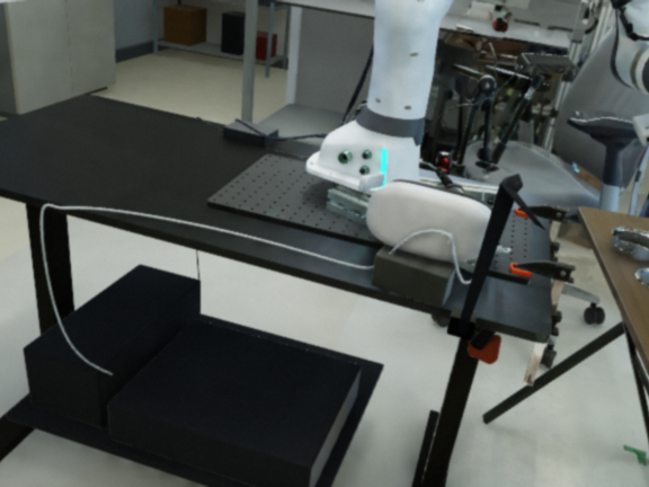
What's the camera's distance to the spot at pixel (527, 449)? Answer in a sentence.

Its depth is about 5.5 feet.

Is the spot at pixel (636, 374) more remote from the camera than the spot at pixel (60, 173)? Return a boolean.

True

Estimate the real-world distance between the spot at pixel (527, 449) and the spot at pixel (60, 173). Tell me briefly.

Estimated: 4.5 feet.

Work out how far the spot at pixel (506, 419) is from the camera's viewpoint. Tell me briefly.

5.9 feet from the camera.

